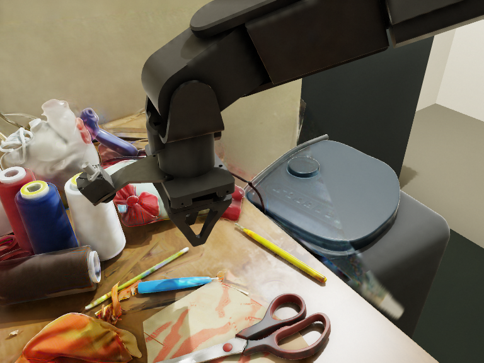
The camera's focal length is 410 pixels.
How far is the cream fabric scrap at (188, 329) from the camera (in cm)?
44.6
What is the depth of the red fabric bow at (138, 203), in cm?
55.4
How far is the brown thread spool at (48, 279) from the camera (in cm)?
46.5
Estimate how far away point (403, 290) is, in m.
0.751
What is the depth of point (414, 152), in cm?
214.1
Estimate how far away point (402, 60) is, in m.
1.414
